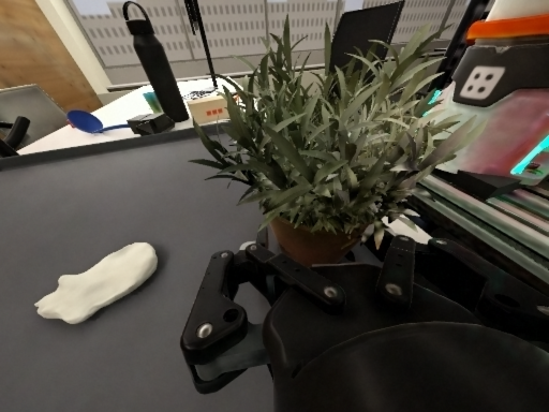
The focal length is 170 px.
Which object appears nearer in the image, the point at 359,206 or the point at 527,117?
the point at 359,206

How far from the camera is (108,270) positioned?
0.154 m

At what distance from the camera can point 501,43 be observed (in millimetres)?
185

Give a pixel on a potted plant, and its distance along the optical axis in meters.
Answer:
(338, 187), 0.070 meters

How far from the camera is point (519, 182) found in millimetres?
224

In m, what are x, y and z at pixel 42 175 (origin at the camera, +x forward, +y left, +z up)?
(0.332, 0.459, 0.060)

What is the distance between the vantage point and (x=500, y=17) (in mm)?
183

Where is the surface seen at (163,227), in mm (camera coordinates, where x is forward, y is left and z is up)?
(209, 139, -27)

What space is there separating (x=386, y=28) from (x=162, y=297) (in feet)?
5.779

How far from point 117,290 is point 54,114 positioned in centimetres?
166.1

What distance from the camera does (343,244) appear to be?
106 mm

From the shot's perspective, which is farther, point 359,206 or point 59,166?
point 59,166

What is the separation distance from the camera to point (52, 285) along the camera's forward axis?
16.3 centimetres

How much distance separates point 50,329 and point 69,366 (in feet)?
0.136

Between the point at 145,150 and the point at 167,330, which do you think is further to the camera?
the point at 145,150

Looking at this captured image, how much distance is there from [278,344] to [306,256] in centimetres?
7.4

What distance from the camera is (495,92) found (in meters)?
0.196

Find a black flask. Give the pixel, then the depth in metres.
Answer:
(168, 94), 0.527 metres

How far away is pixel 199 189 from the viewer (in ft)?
0.870
